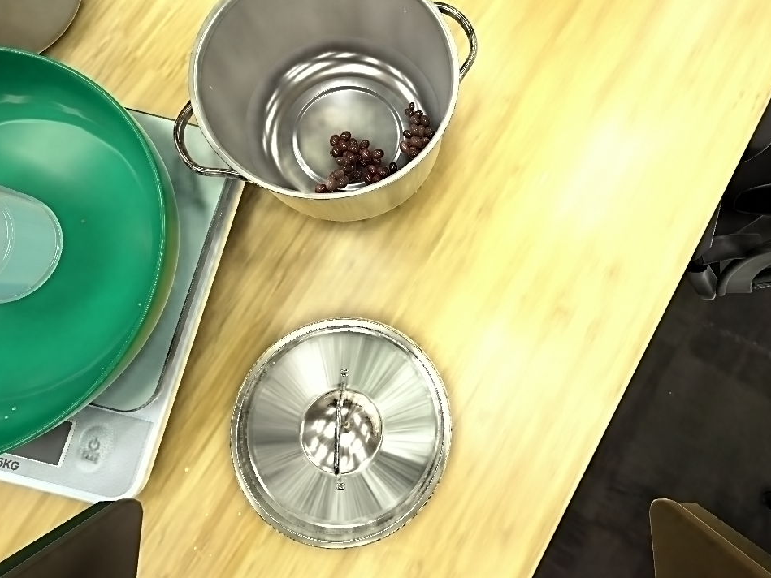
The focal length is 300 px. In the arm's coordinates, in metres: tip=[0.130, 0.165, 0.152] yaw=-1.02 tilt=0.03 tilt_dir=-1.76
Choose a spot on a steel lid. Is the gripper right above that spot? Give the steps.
Steel lid: pixel (390, 462)
Where the gripper would land: (403, 374)
Offset right in the image ~ -0.007 m
Offset up in the image ~ -0.046 m
Image right, in the arm's axes = (cos(yaw), sin(yaw)) = (cos(-1.02), sin(-1.02)) = (0.523, -0.852)
Image up, in the arm's axes = (-sin(yaw), cos(yaw)) = (0.852, 0.523)
Move = offset right * image right + offset up * image up = -0.007 * (0.523, -0.852) + (-0.046) * (0.852, 0.523) = (-0.043, -0.018) m
Goal = tip + move = (0.130, 0.165) + (-0.043, -0.018) = (0.087, 0.147) m
Distance to move = sqrt((-0.043)**2 + (-0.018)**2) = 0.047 m
Lined up (within 0.02 m)? 0.047 >= 0.02, so no
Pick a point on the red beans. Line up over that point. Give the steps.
Red beans: pixel (409, 113)
Where the gripper would land: (403, 374)
Offset right in the image ~ 0.003 m
Offset up in the image ~ 0.154 m
Image right, in the arm's axes = (cos(yaw), sin(yaw)) = (cos(-1.02), sin(-1.02)) = (0.523, -0.852)
Image up, in the arm's axes = (-sin(yaw), cos(yaw)) = (0.852, 0.523)
Move = offset right * image right + offset up * image up = 0.003 * (0.523, -0.852) + 0.154 * (0.852, 0.523) = (0.133, 0.078) m
Goal = tip + move = (0.130, 0.165) + (0.133, 0.078) = (0.263, 0.243) m
Distance to move = sqrt(0.133**2 + 0.078**2) = 0.154 m
Lined up to begin with (within 0.02 m)? 0.154 >= 0.02, so no
